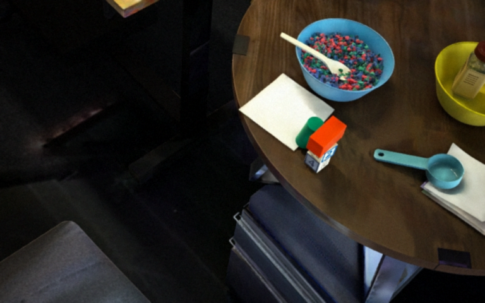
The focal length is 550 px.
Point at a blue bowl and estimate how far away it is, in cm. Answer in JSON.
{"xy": [344, 28], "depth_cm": 101.6}
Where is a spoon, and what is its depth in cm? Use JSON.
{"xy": [334, 64], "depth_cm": 97.8}
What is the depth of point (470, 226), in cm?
86.7
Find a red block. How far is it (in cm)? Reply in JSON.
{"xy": [332, 129], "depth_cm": 83.3}
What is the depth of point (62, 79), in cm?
228.2
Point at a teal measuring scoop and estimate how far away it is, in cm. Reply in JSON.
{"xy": [437, 170], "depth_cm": 91.4}
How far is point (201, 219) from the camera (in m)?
1.988
